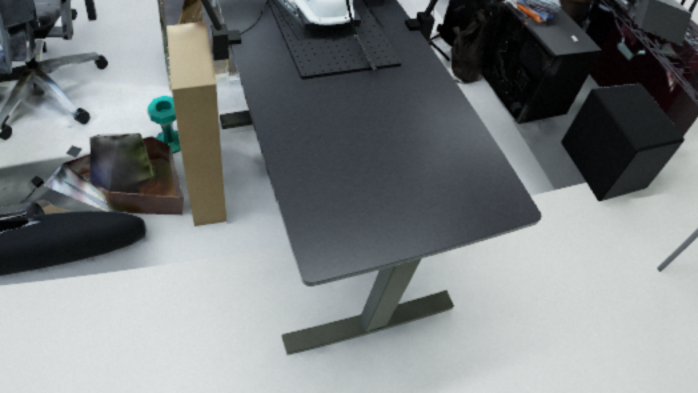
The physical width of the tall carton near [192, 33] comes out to 0.12 meters.
